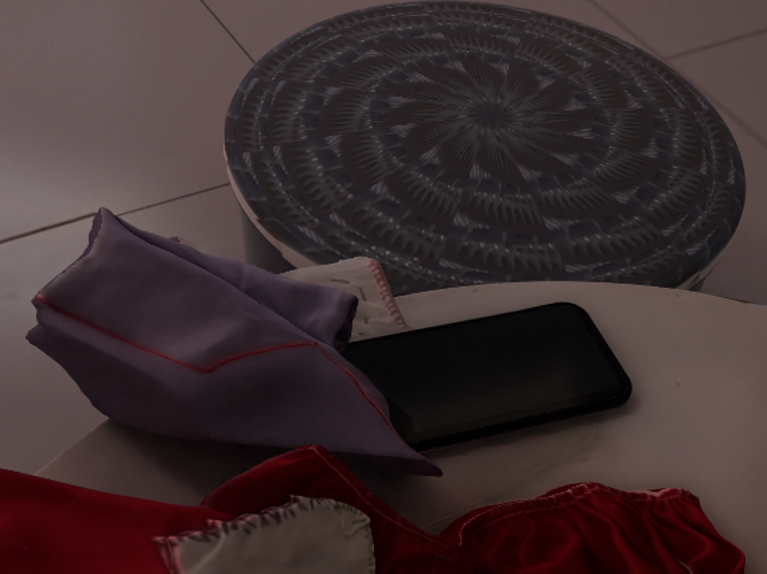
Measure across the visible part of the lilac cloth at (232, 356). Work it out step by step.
Real span ≈ 18.9 cm
Edge pixels: (40, 290), (388, 411)
Span in pixels = √((388 - 40)² + (411 - 290)²) = 368 px
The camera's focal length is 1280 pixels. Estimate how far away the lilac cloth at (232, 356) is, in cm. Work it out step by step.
Distance = focal length × real span / span in pixels = 1280 × 18.9 / 368 = 65.7 cm
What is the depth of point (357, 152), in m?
1.35
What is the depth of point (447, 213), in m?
1.29
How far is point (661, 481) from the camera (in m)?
0.68
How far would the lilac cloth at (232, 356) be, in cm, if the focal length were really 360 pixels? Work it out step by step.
Distance = focal length × real span / span in pixels = 360 × 18.9 / 368 = 18.5 cm
